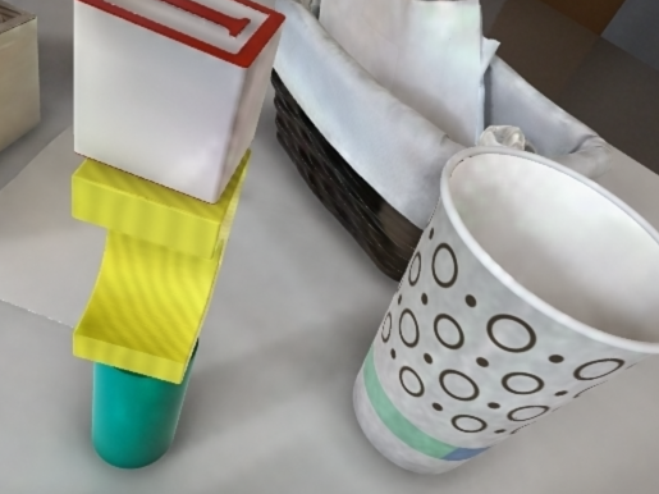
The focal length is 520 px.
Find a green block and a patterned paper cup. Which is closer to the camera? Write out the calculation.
Green block: at (126, 410), depth ≈ 15.2 cm
Patterned paper cup: at (564, 292), depth ≈ 20.7 cm
Comparison: 15.2 < 20.7
Closer to the camera: green block
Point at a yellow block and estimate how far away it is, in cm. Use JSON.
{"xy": [174, 277], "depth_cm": 13.9}
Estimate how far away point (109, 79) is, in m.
0.090
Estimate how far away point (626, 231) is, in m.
0.187
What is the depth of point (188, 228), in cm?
10.3
